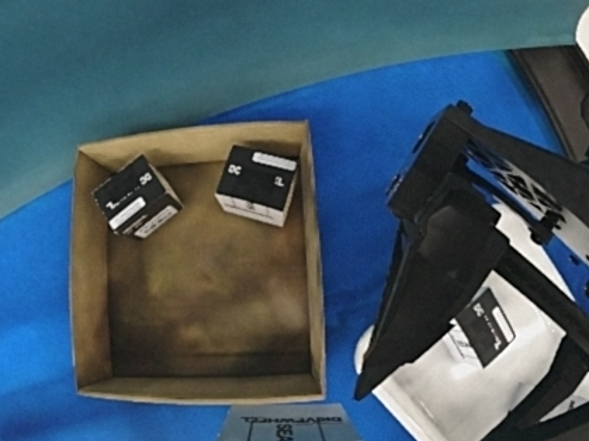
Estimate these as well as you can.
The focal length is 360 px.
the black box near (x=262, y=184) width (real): 5.9 centimetres
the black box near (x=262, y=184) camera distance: 28.2 centimetres
